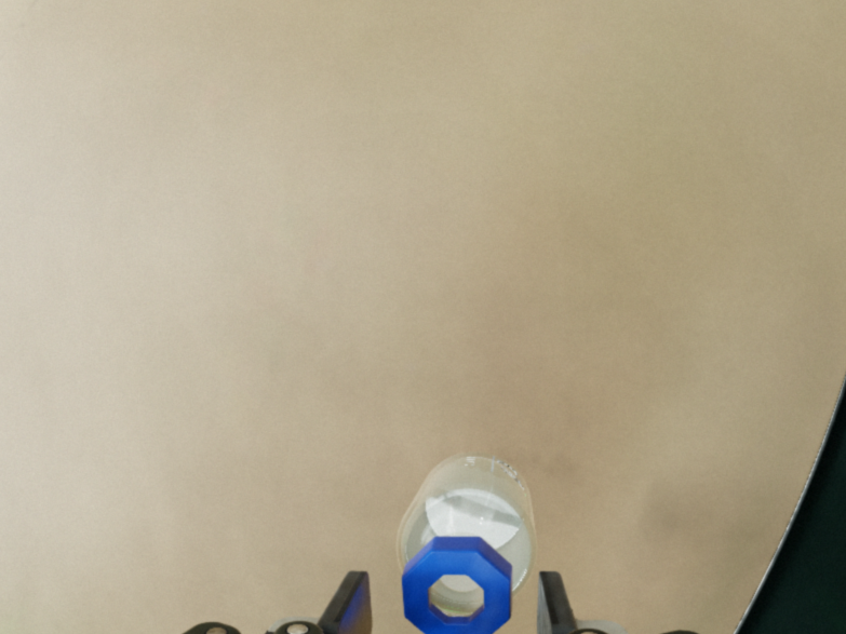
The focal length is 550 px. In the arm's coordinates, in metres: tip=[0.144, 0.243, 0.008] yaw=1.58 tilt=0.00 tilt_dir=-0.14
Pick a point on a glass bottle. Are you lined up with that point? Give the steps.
Glass bottle: at (488, 534)
Going straight down, the gripper lands at: (460, 545)
Gap right in the picture ≈ 0.011 m
Gap up in the picture ≈ 0.011 m
Picture right, in the arm's axes = (cos(yaw), sin(yaw)) = (cos(1.58), sin(1.58)) = (-0.009, 1.000)
Picture up, in the arm's axes = (-sin(yaw), cos(yaw)) = (-1.000, -0.009)
Move = gap right × picture right + gap up × picture up = 0.011 × (-0.009, 1.000) + 0.011 × (-1.000, -0.009) = (-0.011, 0.011) m
Goal = tip + move = (0.144, 0.243) + (-0.011, 0.011) = (0.133, 0.254) m
Distance to move = √((-0.011)² + 0.011²) = 0.016 m
Lined up (within 0.02 m)? 0.016 < 0.02, so yes
